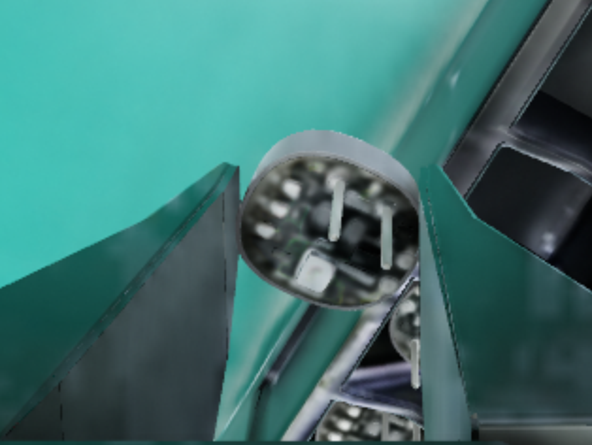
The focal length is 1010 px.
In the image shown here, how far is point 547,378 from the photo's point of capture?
3.15 inches

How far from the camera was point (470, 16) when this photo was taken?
21.0cm

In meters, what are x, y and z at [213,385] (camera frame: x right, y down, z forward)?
(-0.011, 0.022, 0.139)

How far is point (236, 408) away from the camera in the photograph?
25.5 cm

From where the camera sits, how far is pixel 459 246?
111 millimetres

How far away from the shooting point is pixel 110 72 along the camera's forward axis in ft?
0.731

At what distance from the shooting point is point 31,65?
0.224m

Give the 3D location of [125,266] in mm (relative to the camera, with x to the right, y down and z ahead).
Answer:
(-18, 5, 111)

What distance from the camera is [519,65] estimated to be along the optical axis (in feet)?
0.568

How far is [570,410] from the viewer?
2.95 inches

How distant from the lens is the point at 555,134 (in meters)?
0.185

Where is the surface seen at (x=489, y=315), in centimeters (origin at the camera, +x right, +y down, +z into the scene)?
(1.8, 0.9, 9.2)
